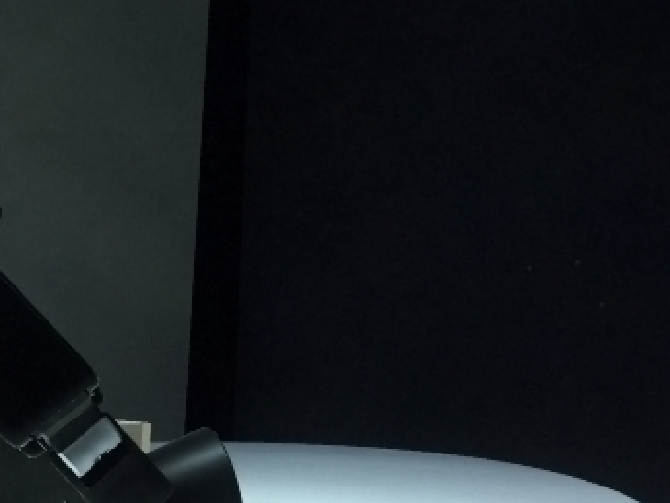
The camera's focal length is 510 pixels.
d_depth(pixel (173, 138), pixel (101, 482)) (cm): 138.8
front-most of pixel (72, 315), pixel (535, 422): pixel (535, 422)
point-to-point distance pixel (568, 16)–pixel (72, 315) (cm): 129.7
less depth (pixel (568, 16) vs pixel (259, 204)): pixel (568, 16)
real distance pixel (101, 482) to pixel (173, 138) (cm): 150.0
